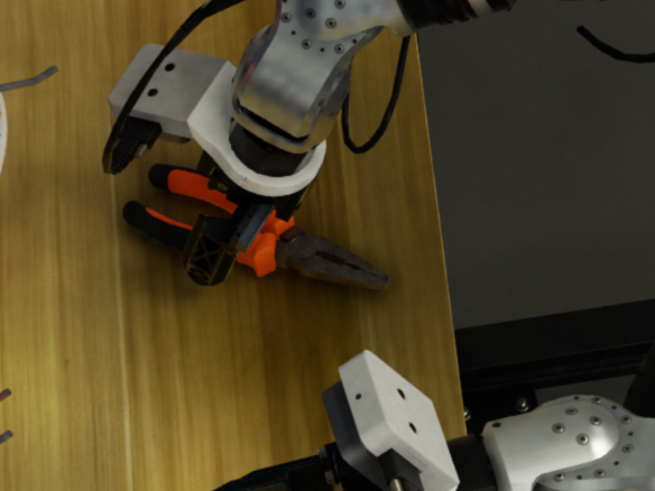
From the lens, pixel x=158, y=99 is about 1.96 m away.
The nearer to the camera, of pixel x=42, y=220 and pixel x=547, y=376, is pixel x=42, y=220.
From the lens, pixel x=99, y=413 is about 2.00 m away.
The estimated depth of pixel x=157, y=253 from the camera is 2.07 m.
The straight-line distance between pixel x=158, y=99 and pixel x=283, y=48 is 0.11 m.
The vector from pixel x=157, y=253 to pixel x=24, y=413 has a length of 0.13 m.
In this image, the depth of pixel x=283, y=48 is roughly 1.87 m.
